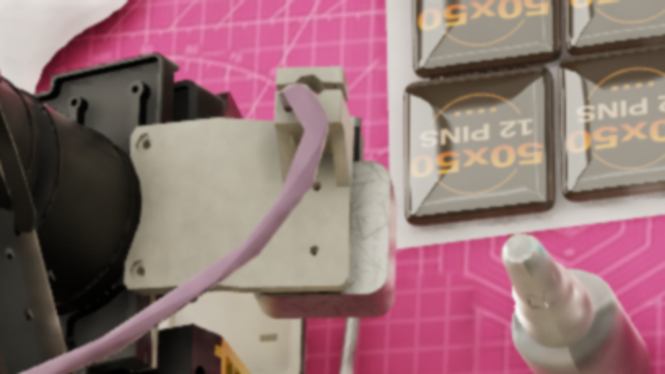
viewer distance to the flat square tile near (477, 121) (m) ... 1.32
estimated width of the flat square tile near (477, 121) (m) ... 0.05
lens-to-bottle nozzle near (527, 256) distance (m) ... 1.19
